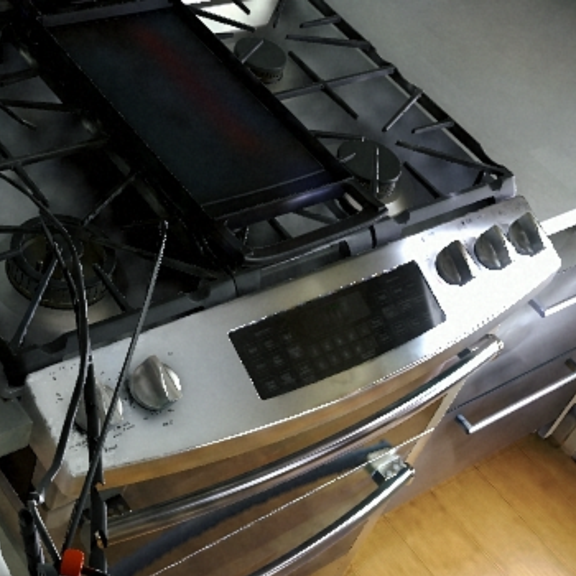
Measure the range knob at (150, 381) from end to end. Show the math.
Physical span ≈ 5.3 cm
Edge pixels: (136, 367), (172, 404)
Apparent span = √((172 - 136)² + (404 - 367)²) = 52 px
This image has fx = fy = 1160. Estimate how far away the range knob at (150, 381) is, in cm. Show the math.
Depth = focal length × physical span / apparent span = 1160 × 5.3 / 52 = 118.2 cm
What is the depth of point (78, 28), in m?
1.486
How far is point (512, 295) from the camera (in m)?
1.467
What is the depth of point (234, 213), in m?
1.297
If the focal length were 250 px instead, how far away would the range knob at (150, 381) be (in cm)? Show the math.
Depth = focal length × physical span / apparent span = 250 × 5.3 / 52 = 25.5 cm
